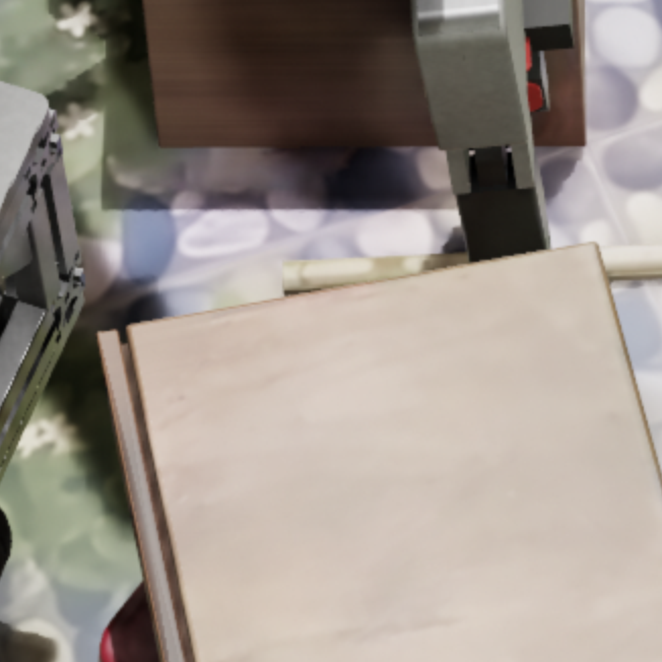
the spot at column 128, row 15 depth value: 2.86 meters
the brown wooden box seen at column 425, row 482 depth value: 2.29 meters
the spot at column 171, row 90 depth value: 2.77 meters
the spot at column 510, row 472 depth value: 2.29 meters
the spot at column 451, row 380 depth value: 2.31 meters
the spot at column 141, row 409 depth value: 2.33 meters
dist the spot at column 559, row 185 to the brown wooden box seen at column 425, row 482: 0.53 meters
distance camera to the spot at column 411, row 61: 2.74 meters
